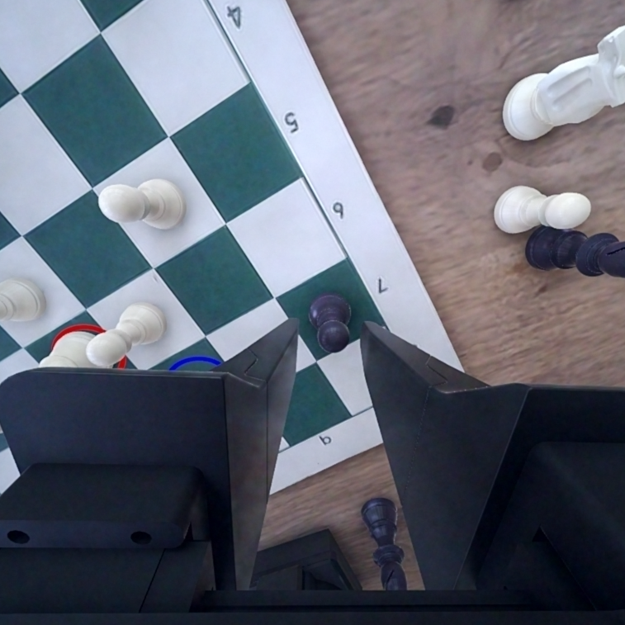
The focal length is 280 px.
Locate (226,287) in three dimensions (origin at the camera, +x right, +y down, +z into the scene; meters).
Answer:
(-0.038, -0.013, 0.129)

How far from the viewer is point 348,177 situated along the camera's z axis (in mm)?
110

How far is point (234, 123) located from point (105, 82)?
0.160 feet

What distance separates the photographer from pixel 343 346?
0.105 m

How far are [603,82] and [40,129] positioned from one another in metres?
0.193

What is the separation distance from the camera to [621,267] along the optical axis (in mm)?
90

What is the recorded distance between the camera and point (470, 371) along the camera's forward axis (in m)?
0.149

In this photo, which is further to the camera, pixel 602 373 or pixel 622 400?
pixel 602 373

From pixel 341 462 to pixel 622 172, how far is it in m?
0.196

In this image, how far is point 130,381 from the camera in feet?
0.119

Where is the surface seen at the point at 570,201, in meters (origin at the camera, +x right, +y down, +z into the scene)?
(0.088, -0.039, 0.088)

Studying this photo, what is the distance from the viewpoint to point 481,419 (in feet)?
0.151

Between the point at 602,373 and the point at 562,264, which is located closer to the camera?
the point at 562,264

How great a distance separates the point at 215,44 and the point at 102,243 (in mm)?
91

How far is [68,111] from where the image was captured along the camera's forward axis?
10.3cm

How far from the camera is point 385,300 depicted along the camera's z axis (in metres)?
0.131

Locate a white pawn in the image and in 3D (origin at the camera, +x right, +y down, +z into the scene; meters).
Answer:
(116, 201), at (-0.060, -0.036, 0.086)

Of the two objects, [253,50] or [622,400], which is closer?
[622,400]
